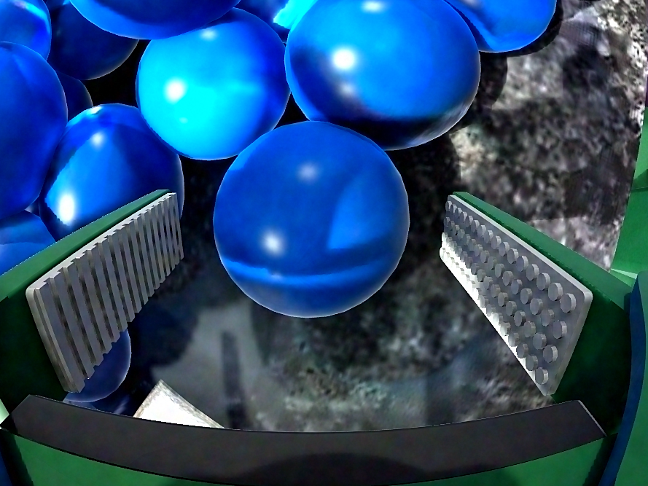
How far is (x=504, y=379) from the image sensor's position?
141mm

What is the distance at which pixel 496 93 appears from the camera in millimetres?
136

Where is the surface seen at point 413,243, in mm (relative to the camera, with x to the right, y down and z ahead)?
(37, 0, 146)

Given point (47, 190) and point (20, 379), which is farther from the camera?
point (47, 190)

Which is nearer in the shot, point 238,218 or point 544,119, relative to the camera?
point 238,218

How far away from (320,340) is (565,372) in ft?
0.380

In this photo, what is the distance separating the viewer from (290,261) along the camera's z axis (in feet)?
0.303

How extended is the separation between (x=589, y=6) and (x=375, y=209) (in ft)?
0.572

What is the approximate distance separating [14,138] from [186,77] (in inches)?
2.38

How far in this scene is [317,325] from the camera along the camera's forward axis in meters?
0.155

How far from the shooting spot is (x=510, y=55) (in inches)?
5.27

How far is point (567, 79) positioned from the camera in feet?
0.424

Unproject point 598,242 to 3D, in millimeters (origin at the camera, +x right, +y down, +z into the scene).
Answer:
(126, -1, 131)

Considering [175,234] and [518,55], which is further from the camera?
[518,55]

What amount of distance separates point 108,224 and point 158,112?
0.181ft

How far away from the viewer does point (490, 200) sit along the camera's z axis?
140 mm

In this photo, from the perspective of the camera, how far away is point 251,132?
122 mm
